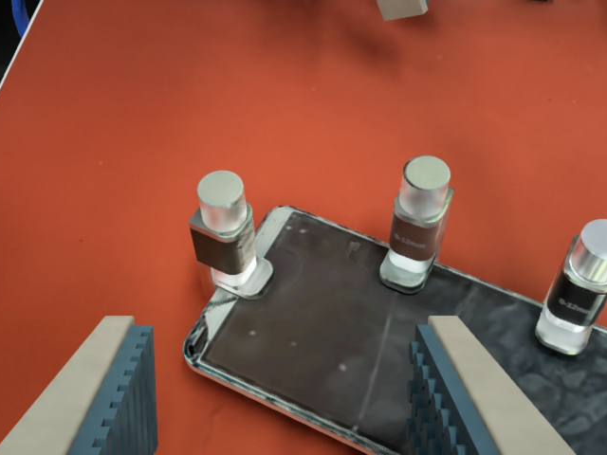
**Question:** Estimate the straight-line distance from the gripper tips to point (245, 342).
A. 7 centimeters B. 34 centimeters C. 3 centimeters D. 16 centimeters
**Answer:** D

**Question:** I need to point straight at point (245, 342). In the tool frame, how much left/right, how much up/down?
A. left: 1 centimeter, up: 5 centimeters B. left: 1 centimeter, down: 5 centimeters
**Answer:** B

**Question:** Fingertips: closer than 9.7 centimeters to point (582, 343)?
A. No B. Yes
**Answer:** A

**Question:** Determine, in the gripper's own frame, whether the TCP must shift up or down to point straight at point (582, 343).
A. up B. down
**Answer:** B

